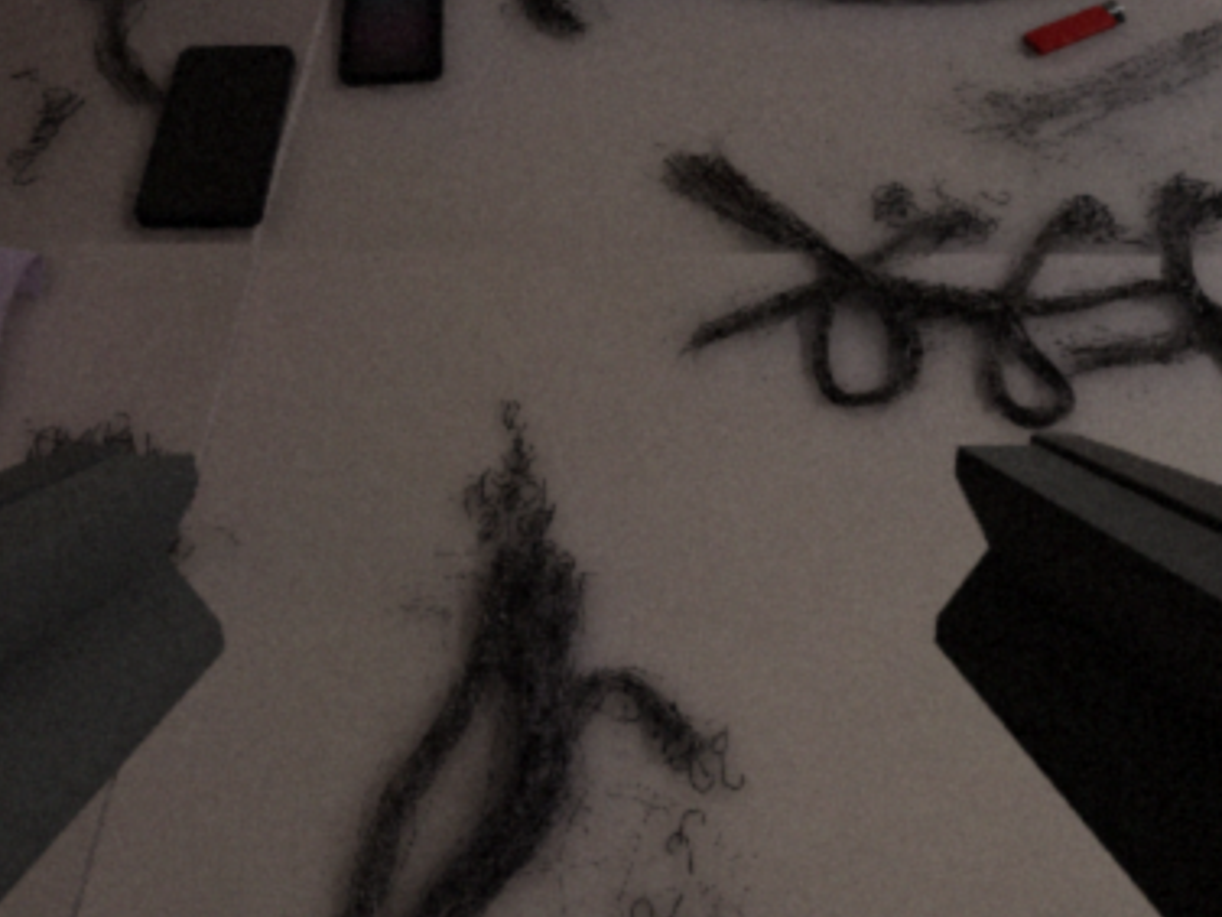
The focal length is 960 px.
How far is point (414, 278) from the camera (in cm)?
56.9
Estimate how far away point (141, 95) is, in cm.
65.0
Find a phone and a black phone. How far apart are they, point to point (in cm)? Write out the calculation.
Phone: at (378, 24), depth ≈ 67.5 cm
Black phone: at (193, 141), depth ≈ 61.5 cm
Offset across the image ≈ 15.2 cm
Depth offset = 67.5 - 61.5 = 6.0 cm
Straight-line distance = sqrt(offset across the image^2 + depth offset^2) = sqrt(15.2^2 + 6.0^2) = 16.3 cm
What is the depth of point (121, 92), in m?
0.647
